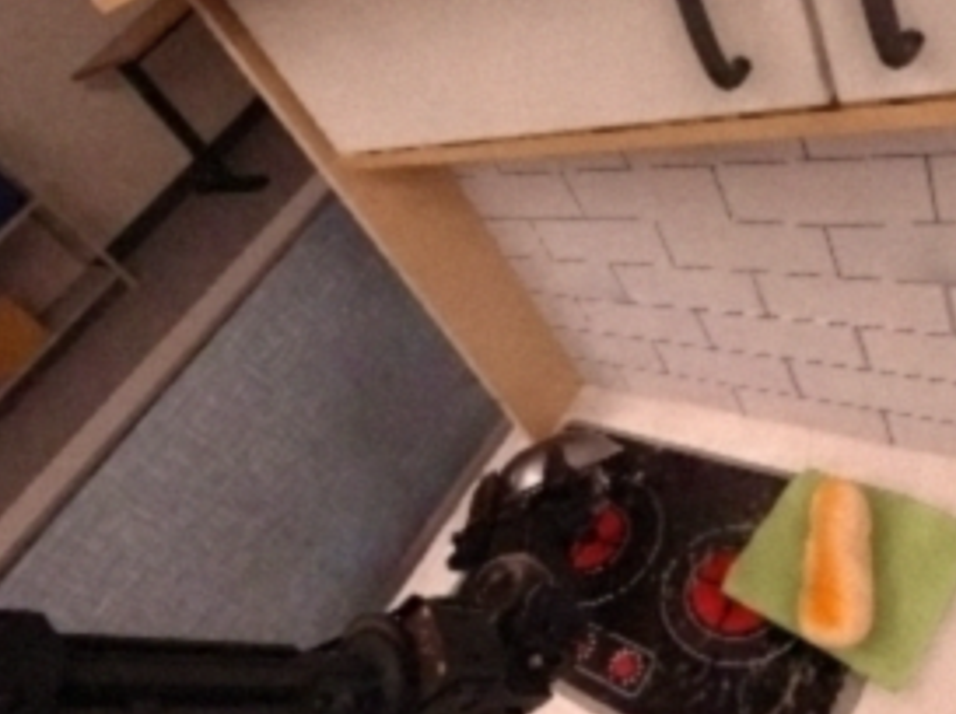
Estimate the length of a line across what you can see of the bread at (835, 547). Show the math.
Actual size ~ 9.7 cm
Opposite edges: (835, 480), (835, 647)
Apparent size = 647 - 480 = 167 px
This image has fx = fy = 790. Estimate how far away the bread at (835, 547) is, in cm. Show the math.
Distance from the camera = focal length * actual size / apparent size = 790 * 9.7 / 167 = 45.9 cm
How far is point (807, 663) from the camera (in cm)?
43.6
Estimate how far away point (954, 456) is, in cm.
47.0
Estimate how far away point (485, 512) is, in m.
0.463
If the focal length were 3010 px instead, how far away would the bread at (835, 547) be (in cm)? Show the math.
Distance from the camera = focal length * actual size / apparent size = 3010 * 9.7 / 167 = 174.8 cm
